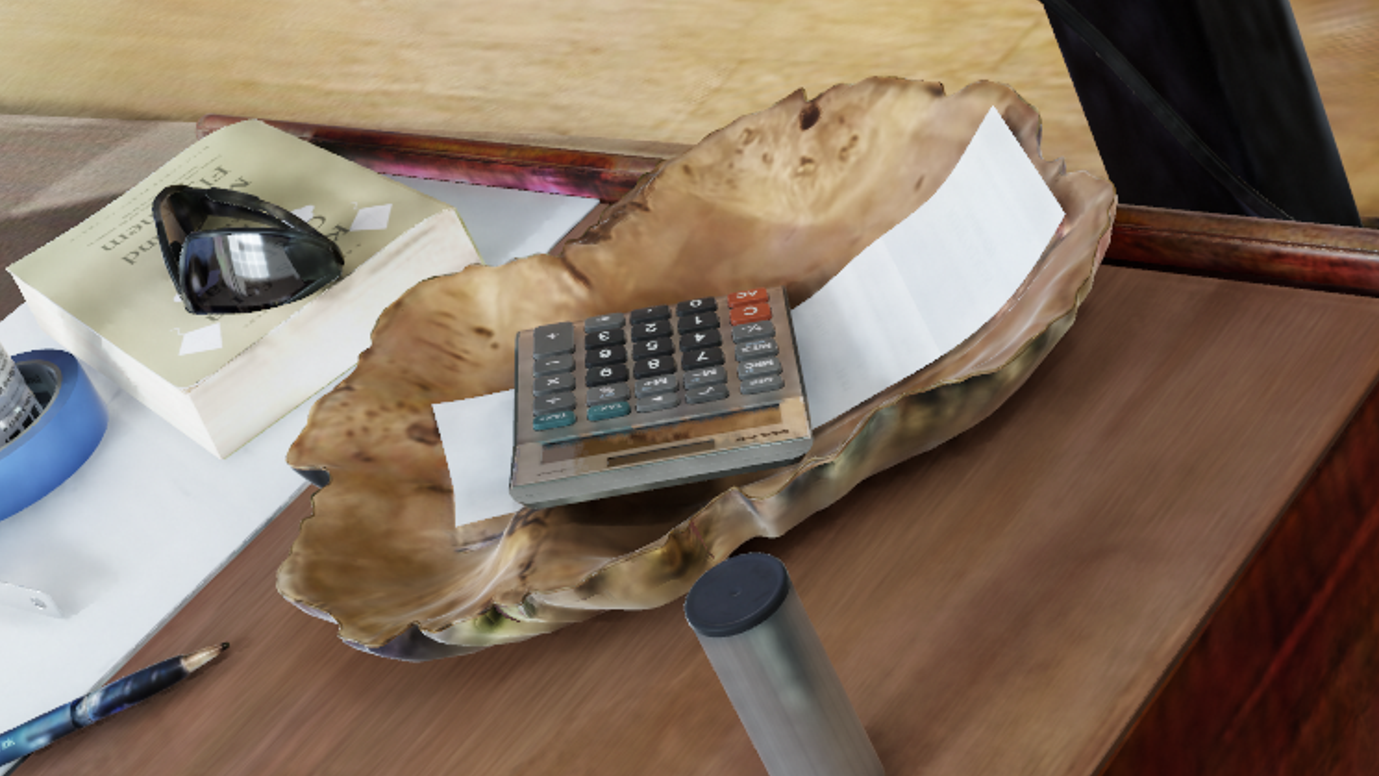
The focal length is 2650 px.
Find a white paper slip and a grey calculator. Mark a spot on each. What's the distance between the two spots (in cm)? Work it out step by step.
White paper slip: at (920, 286), depth ~ 94.5 cm
Grey calculator: at (580, 445), depth ~ 88.9 cm
Difference in the image plane ~ 12.8 cm
Depth difference = 94.5 - 88.9 = 5.6 cm
Straight-line distance = sqrt(difference in the image plane**2 + depth difference**2) = sqrt(12.8**2 + 5.6**2) = 14.0 cm
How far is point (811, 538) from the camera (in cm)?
88.5
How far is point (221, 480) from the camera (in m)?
1.063
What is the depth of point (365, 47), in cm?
247.3
